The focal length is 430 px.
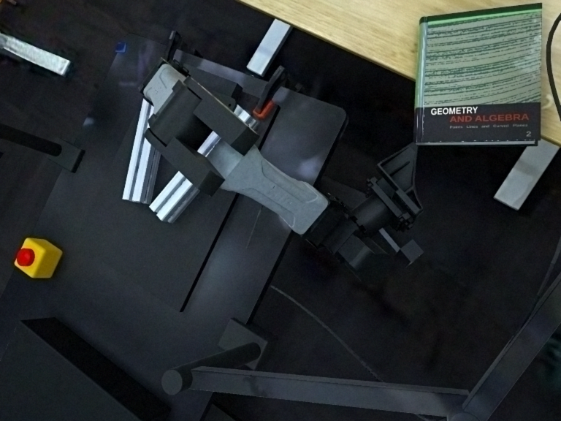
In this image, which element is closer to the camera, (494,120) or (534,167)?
(494,120)

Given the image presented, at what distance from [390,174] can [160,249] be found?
0.491 metres

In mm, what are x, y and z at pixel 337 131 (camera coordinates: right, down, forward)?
(107, -150, 803)

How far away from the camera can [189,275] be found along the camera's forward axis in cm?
84.6

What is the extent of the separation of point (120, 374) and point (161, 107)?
0.585m

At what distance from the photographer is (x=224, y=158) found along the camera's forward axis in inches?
19.89

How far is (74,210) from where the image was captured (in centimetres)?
99.2

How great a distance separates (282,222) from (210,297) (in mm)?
207

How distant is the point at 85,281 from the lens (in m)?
0.949

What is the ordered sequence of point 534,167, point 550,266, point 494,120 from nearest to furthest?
point 550,266
point 494,120
point 534,167

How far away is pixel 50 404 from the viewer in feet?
2.687

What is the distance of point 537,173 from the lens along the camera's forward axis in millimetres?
1331

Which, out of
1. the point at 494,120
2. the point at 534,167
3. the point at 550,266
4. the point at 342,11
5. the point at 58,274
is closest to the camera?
the point at 550,266

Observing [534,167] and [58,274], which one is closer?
[58,274]

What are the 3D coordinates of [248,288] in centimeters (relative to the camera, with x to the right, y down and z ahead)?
(-6.1, 14.9, 81.4)

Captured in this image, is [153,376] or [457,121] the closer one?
[457,121]

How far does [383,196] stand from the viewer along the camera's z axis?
67.8cm

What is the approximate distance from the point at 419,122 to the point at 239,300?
0.470 meters

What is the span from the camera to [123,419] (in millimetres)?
760

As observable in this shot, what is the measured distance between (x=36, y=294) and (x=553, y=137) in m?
1.112

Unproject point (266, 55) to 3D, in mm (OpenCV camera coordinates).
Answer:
(-58, -629, 1723)

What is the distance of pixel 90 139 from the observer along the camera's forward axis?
3.311 ft

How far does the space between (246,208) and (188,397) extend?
15.01 inches
